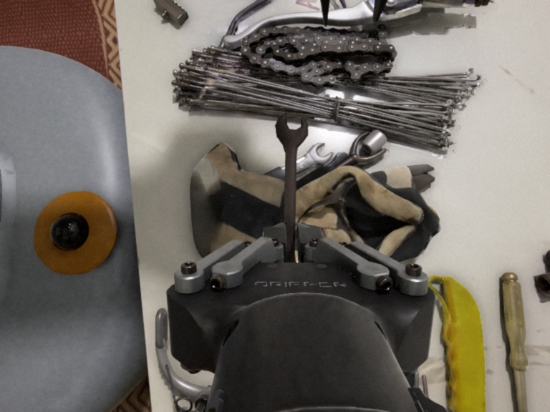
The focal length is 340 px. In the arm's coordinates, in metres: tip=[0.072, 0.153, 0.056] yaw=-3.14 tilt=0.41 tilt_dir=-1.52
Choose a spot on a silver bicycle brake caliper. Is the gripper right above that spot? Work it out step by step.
Silver bicycle brake caliper: at (179, 384)
Going straight down, the gripper lands at: (288, 236)
Error right in the picture: about -0.096 m
Error up in the picture: about -0.131 m
Picture right, in the arm's axes = (cos(yaw), sin(yaw)) = (cos(-3.14), sin(-3.14)) = (-1.000, -0.002)
Picture up, in the arm's axes = (-sin(yaw), cos(yaw)) = (0.002, -1.000)
Move = error right * picture right + error up * picture up = -0.096 * (-1.000, -0.002) + (-0.131) * (0.002, -1.000) = (0.096, 0.131) m
New position = tip + move = (0.072, 0.153) + (0.096, 0.131) = (0.168, 0.284) m
Length of the move = sqrt(0.096^2 + 0.131^2) = 0.162 m
Lined up (within 0.02 m)? 0.162 >= 0.02, so no
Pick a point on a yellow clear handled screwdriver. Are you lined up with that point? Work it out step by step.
Yellow clear handled screwdriver: at (514, 322)
Going straight down, the gripper lands at: (288, 236)
Error right in the picture: about 0.203 m
Error up in the picture: about -0.074 m
Picture right, in the arm's axes = (cos(yaw), sin(yaw)) = (cos(-3.14), sin(-3.14)) = (-1.000, -0.002)
Picture up, in the arm's axes = (-sin(yaw), cos(yaw)) = (0.002, -1.000)
Move = error right * picture right + error up * picture up = 0.203 * (-1.000, -0.002) + (-0.074) * (0.002, -1.000) = (-0.203, 0.074) m
New position = tip + move = (0.072, 0.153) + (-0.203, 0.074) = (-0.131, 0.227) m
Length of the move = sqrt((-0.203)^2 + 0.074^2) = 0.216 m
Lined up (within 0.02 m)? 0.216 >= 0.02, so no
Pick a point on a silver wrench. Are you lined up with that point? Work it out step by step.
Silver wrench: at (311, 162)
Going straight down, the gripper lands at: (288, 236)
Error right in the picture: about 0.024 m
Error up in the picture: about 0.077 m
Picture right, in the arm's axes = (cos(yaw), sin(yaw)) = (cos(-3.14), sin(-3.14)) = (-1.000, -0.002)
Picture up, in the arm's axes = (-sin(yaw), cos(yaw)) = (0.002, -1.000)
Move = error right * picture right + error up * picture up = 0.024 * (-1.000, -0.002) + 0.077 * (0.002, -1.000) = (-0.024, -0.077) m
New position = tip + move = (0.072, 0.153) + (-0.024, -0.077) = (0.048, 0.076) m
Length of the move = sqrt((-0.024)^2 + (-0.077)^2) = 0.081 m
Lined up (within 0.02 m)? 0.081 >= 0.02, so no
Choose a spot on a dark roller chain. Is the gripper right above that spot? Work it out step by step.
Dark roller chain: at (353, 45)
Going straight down, the gripper lands at: (288, 236)
Error right in the picture: about 0.065 m
Error up in the picture: about 0.191 m
Picture right, in the arm's axes = (cos(yaw), sin(yaw)) = (cos(-3.14), sin(-3.14)) = (-1.000, -0.002)
Picture up, in the arm's axes = (-sin(yaw), cos(yaw)) = (0.002, -1.000)
Move = error right * picture right + error up * picture up = 0.065 * (-1.000, -0.002) + 0.191 * (0.002, -1.000) = (-0.065, -0.191) m
New position = tip + move = (0.072, 0.153) + (-0.065, -0.191) = (0.007, -0.038) m
Length of the move = sqrt((-0.065)^2 + (-0.191)^2) = 0.202 m
Lined up (within 0.02 m)? 0.202 >= 0.02, so no
